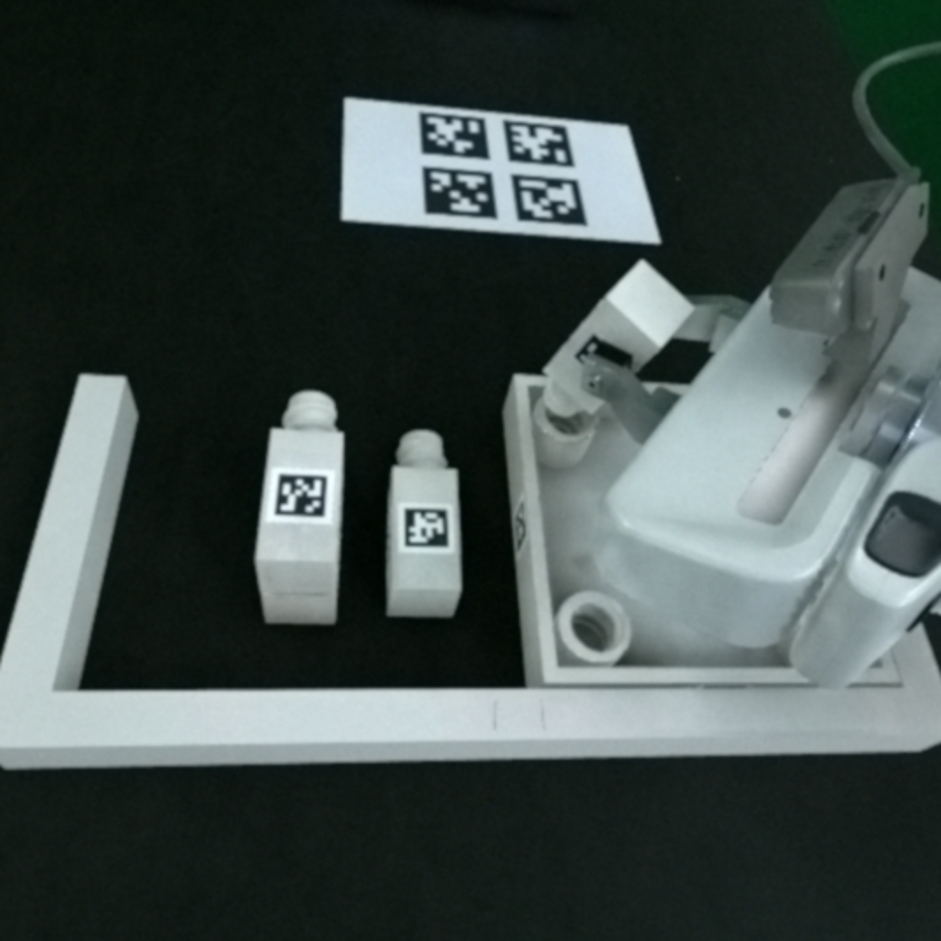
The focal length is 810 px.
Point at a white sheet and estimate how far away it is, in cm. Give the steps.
Position in the image: (410, 160)
Edge pixels: (343, 159), (643, 181)
Apparent size = √((643 - 343)² + (181 - 159)²) = 301 px
Real size ≈ 21.1 cm
Depth = focal length × real size / apparent size = 810 × 21.1 / 301 = 56.8 cm
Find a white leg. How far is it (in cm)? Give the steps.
Position in the image: (424, 523)
Edge pixels: (423, 431), (423, 615)
Apparent size = 615 - 431 = 184 px
Real size ≈ 8.9 cm
Depth = focal length × real size / apparent size = 810 × 8.9 / 184 = 39.2 cm
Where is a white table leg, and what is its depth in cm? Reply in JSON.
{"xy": [646, 322], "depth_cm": 32.5}
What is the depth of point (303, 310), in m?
0.46
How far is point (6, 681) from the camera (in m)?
0.30
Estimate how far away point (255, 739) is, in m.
0.30
